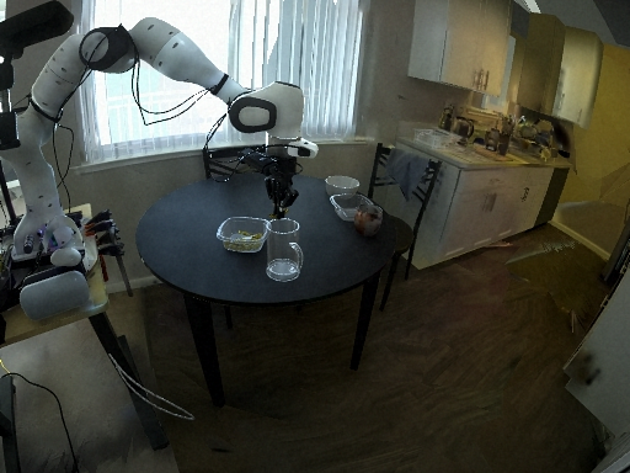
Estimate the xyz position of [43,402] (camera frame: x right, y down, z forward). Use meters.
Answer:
(-1.344, 0.820, 1.004)

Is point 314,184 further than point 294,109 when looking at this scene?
Yes

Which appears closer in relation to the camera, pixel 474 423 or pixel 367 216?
pixel 367 216

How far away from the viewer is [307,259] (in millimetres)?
1016

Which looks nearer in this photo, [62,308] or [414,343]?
[62,308]

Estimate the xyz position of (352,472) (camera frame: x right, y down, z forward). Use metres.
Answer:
(0.151, 0.945, 1.021)

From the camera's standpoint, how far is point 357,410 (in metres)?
1.29

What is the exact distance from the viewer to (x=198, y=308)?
0.92 meters

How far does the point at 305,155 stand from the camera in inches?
29.26

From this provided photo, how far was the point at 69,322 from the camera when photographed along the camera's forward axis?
21.94 inches

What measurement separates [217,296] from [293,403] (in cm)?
78.4

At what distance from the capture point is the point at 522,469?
0.94 metres

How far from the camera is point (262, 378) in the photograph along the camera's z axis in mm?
1408

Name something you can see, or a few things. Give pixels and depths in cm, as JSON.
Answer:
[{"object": "clear glass mug", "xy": [282, 258], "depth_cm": 86.9}, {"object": "copper mug", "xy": [367, 224], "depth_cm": 113.7}, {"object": "chair", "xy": [404, 233], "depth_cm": 183.8}, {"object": "grey towel", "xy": [407, 163], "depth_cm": 196.2}, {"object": "white bowl", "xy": [334, 190], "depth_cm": 140.3}, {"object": "clear lunch box", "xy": [229, 233], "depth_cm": 109.8}]

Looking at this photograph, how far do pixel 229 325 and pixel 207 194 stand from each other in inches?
28.95

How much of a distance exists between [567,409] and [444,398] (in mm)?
802

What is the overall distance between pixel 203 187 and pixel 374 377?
1.27 m

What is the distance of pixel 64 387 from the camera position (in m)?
1.12
